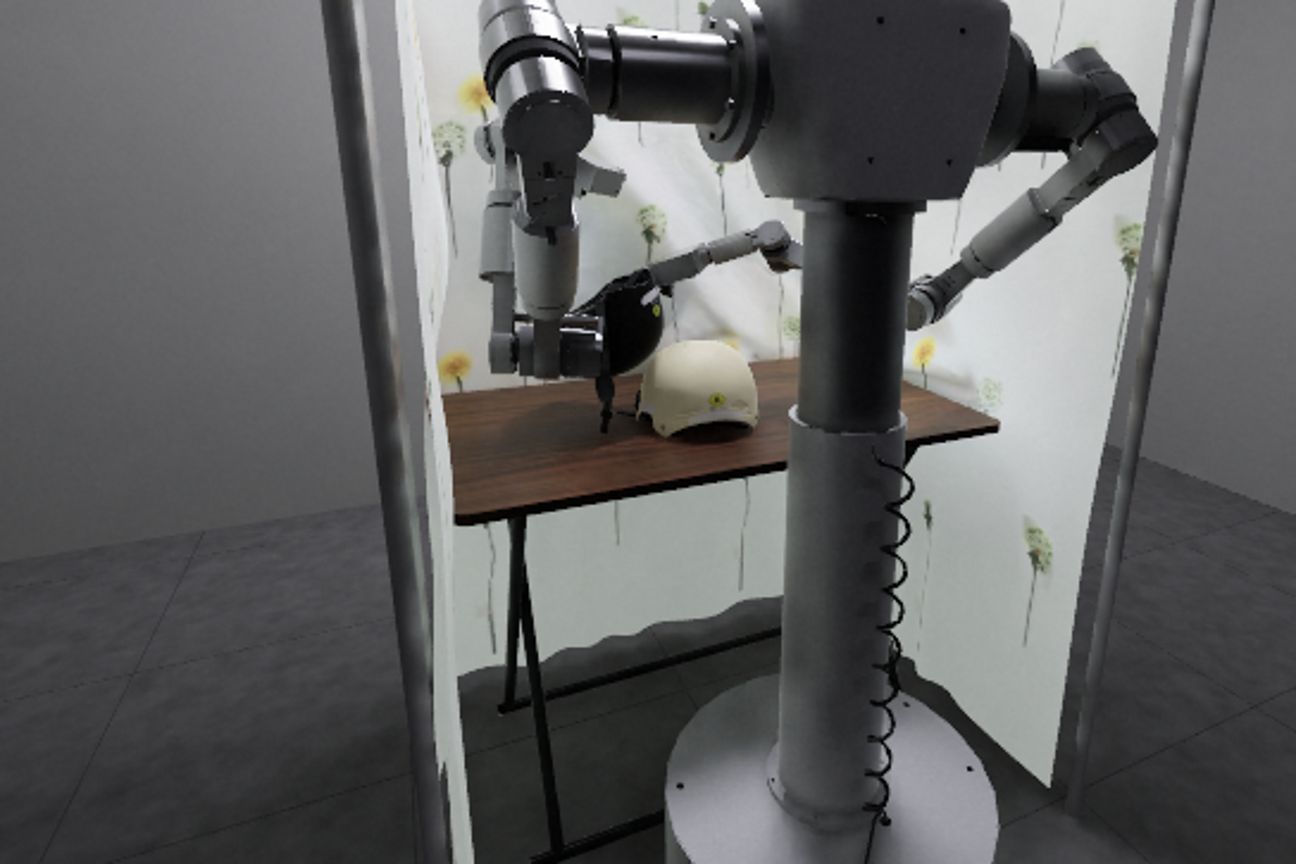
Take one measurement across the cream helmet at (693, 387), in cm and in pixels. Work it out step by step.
Physical size: about 21.7 cm
Edges: (636, 395), (752, 380)
Size in the image = sqrt((752 - 636)^2 + (395 - 380)^2) = 117 px
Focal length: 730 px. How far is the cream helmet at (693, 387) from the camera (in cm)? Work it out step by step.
Depth = focal length * physical size / size in the image = 730 * 21.7 / 117 = 135.4 cm
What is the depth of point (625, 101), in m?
0.73
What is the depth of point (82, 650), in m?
1.84
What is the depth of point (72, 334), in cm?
218.2
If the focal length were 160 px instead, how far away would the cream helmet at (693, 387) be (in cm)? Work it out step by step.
Depth = focal length * physical size / size in the image = 160 * 21.7 / 117 = 29.7 cm
